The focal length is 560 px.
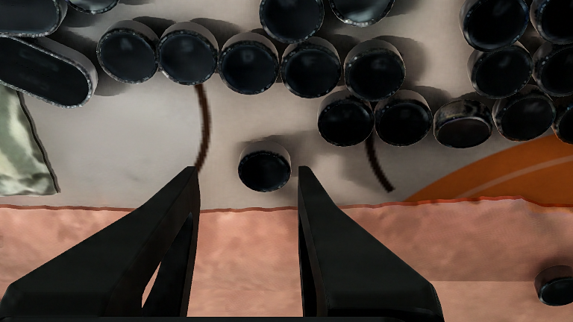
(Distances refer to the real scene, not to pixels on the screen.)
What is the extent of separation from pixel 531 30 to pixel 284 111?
0.074m

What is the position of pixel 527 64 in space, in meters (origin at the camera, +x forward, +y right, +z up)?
(0.152, 0.065, 0.026)

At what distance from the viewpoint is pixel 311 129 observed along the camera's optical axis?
0.177m

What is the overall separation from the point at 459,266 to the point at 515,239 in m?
0.023

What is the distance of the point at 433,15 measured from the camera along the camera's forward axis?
154 millimetres

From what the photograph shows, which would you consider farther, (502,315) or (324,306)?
(502,315)

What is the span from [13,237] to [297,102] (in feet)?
0.384

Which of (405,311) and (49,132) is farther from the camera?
(49,132)

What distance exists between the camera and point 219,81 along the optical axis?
16.7cm

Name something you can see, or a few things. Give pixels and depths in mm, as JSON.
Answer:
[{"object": "keycap", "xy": [135, 39], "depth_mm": 147}]

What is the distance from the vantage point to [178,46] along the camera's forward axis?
0.149 m

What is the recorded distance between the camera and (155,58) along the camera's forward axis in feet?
0.493

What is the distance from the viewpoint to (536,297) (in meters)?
0.224

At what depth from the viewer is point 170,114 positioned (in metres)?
0.174

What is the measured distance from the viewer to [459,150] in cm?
18.2

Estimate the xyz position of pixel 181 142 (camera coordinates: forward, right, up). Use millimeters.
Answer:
(180, -34, 6)

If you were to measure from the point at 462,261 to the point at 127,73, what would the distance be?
0.139m
